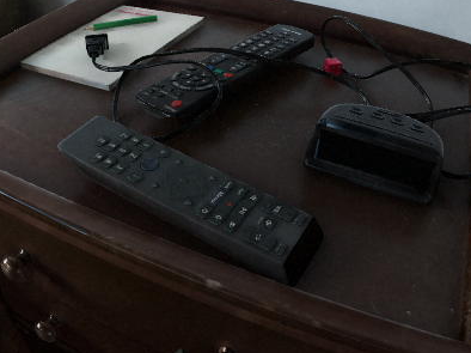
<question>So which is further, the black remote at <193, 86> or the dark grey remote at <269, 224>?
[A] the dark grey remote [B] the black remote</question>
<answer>[B]</answer>
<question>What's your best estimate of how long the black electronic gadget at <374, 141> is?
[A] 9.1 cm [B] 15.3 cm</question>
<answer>[A]</answer>
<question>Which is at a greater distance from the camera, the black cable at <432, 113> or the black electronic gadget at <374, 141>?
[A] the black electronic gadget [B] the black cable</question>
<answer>[B]</answer>
